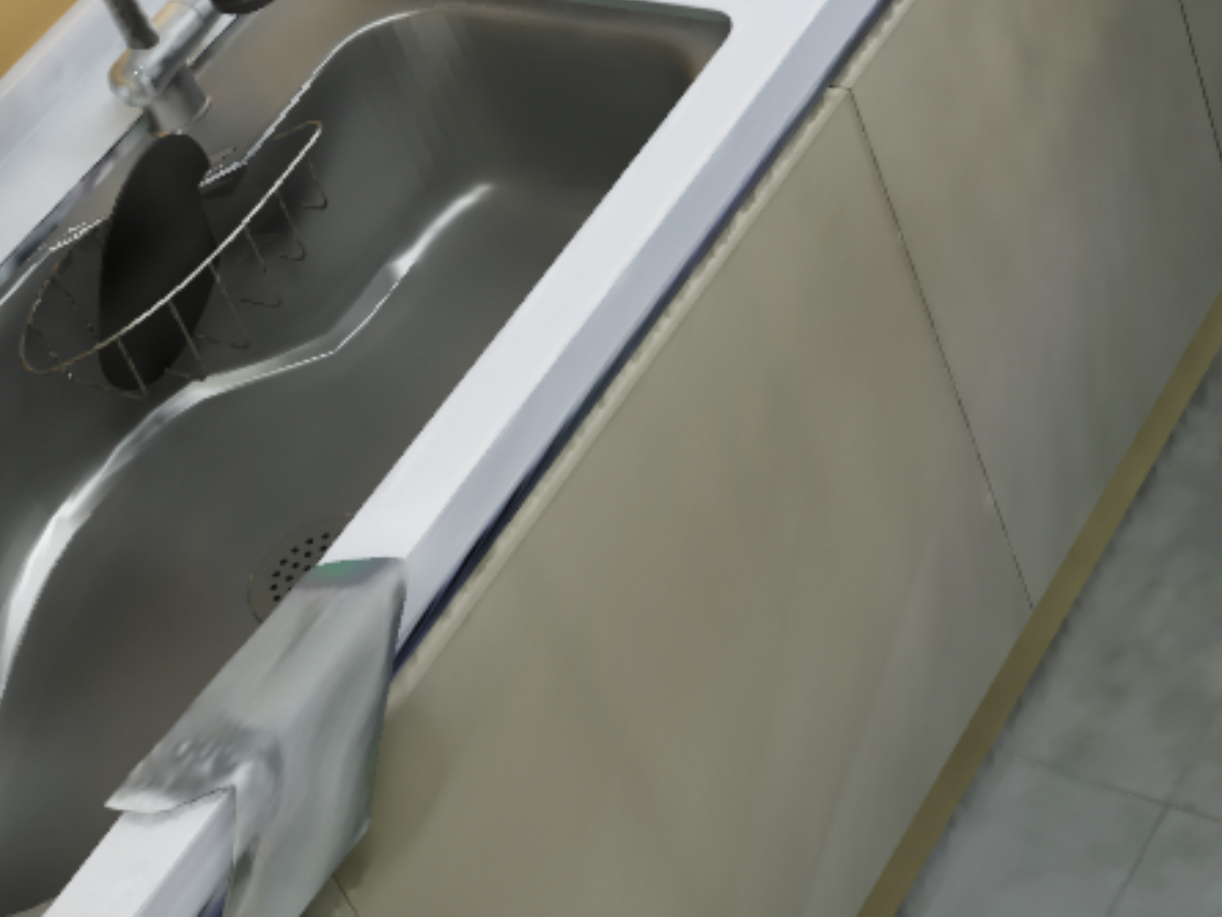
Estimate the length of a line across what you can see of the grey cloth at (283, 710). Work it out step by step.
True size ≈ 12.2 cm
Edge pixels: (228, 663), (373, 789)
Apparent size = √((373 − 228)² + (789 − 663)²) = 192 px
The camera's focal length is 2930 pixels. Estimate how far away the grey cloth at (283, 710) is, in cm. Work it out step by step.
Depth = focal length × true size ÷ apparent size = 2930 × 12.2 ÷ 192 = 186.2 cm
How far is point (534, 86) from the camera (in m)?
2.345
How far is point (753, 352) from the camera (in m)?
2.155
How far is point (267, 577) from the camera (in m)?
2.186
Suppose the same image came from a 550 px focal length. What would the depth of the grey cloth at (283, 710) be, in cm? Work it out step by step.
Depth = focal length × true size ÷ apparent size = 550 × 12.2 ÷ 192 = 34.9 cm
